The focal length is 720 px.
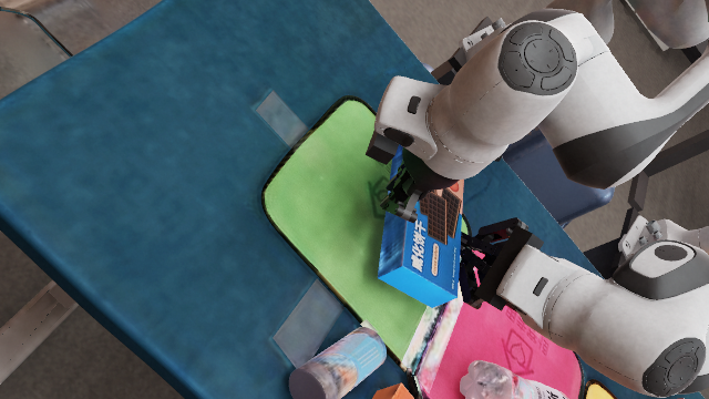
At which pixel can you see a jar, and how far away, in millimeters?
[359, 358], 790 millimeters

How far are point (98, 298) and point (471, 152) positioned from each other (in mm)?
381

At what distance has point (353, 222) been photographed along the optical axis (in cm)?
94.5

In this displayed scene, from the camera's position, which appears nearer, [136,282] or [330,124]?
[136,282]

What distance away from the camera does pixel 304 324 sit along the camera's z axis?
0.827 meters

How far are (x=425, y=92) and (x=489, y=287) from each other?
8.91 inches

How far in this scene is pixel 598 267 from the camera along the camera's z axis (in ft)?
4.690

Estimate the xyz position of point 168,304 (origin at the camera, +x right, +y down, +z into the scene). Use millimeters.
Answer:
(-186, 105, 725)

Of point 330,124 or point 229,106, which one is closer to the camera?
point 229,106

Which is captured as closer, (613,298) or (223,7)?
(613,298)

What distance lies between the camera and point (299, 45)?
1.021 m

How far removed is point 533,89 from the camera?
606mm

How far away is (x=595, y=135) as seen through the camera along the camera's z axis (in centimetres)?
66.6

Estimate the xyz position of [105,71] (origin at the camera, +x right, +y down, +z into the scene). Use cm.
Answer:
(-27.1, -14.0, 78.8)

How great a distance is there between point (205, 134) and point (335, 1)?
0.388 metres

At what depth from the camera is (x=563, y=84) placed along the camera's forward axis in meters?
0.614

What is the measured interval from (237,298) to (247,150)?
7.59 inches

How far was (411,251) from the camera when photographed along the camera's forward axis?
865mm
